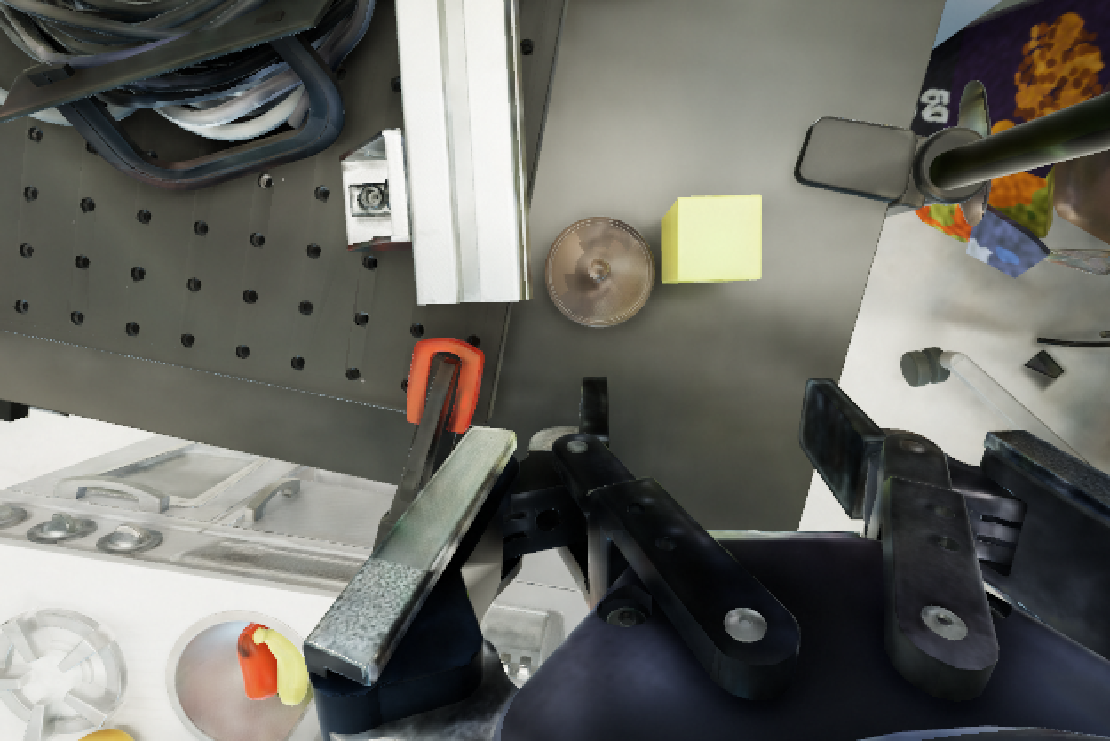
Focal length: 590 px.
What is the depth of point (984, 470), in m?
0.12
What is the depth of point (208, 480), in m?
0.83
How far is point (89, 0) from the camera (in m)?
0.21
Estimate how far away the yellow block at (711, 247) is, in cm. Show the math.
True size ≈ 2.9 cm
Edge pixels: (711, 197), (711, 282)
Size in pixels = 282 - 197 = 85 px
Distance = focal length * true size / size in pixels = 590 * 2.9 / 85 = 20.1 cm
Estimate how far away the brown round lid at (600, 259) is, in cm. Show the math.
True size ≈ 4.9 cm
Edge pixels: (600, 217), (600, 326)
Size in pixels = 326 - 217 = 109 px
Distance = focal length * true size / size in pixels = 590 * 4.9 / 109 = 26.5 cm
